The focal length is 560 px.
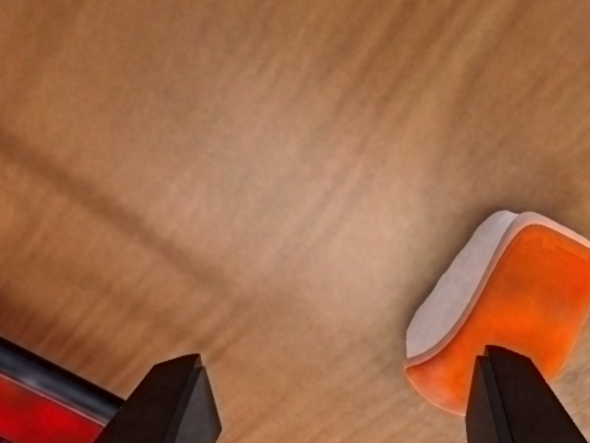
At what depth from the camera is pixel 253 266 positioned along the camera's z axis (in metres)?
0.162

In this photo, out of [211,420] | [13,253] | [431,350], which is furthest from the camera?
[13,253]

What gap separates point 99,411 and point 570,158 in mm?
129

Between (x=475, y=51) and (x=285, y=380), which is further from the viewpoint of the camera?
(x=285, y=380)

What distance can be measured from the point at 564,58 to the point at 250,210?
0.086 metres

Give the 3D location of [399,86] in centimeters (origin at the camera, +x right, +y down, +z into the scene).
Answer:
(2.5, -3.2, 13.1)

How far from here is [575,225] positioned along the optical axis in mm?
146

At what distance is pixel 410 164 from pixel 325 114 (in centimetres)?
2.5

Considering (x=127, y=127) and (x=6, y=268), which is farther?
(x=6, y=268)

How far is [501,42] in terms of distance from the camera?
124 mm

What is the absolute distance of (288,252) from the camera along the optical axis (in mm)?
158

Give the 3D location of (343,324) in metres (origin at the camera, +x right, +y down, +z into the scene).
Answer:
(0.015, 0.032, 0.170)

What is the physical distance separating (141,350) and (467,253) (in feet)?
0.347

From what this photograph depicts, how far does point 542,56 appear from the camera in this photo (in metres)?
0.124

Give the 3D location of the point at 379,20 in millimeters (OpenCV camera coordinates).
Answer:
(19, -45, 124)

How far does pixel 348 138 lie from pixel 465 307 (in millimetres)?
51

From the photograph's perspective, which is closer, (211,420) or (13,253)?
(211,420)

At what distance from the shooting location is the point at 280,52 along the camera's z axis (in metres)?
0.130

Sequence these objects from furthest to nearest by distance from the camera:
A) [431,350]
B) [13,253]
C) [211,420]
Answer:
[13,253] → [431,350] → [211,420]

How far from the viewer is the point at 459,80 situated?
0.129 m

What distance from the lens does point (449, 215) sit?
14.8cm

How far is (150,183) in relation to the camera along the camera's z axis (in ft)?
0.494

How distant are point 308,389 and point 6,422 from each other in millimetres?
93
